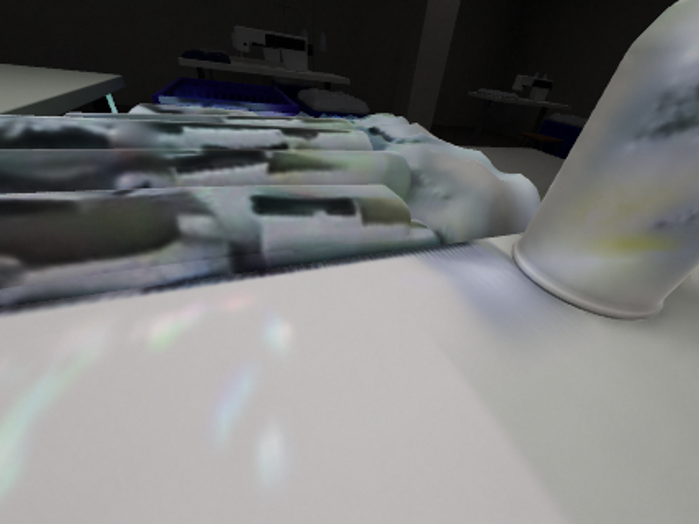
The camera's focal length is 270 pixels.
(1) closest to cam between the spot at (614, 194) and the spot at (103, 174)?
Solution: the spot at (614, 194)
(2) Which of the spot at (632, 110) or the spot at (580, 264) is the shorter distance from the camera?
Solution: the spot at (632, 110)
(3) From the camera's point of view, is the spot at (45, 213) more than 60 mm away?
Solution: yes
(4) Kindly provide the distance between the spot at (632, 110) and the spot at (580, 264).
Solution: 83 mm
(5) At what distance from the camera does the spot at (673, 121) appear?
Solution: 110 mm
